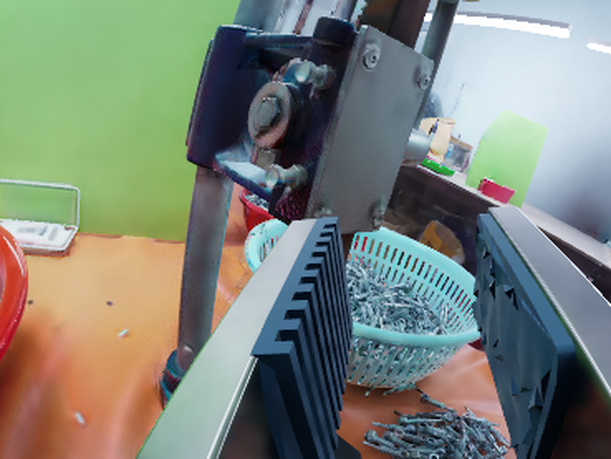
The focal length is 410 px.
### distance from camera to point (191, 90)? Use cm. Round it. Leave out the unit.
54

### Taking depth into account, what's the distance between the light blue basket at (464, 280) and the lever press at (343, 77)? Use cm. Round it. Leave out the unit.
42

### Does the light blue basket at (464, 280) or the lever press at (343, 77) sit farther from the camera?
light blue basket

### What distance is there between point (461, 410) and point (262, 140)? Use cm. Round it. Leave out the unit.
37

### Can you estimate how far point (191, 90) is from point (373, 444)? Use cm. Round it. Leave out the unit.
49

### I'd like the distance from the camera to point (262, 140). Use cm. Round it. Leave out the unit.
18

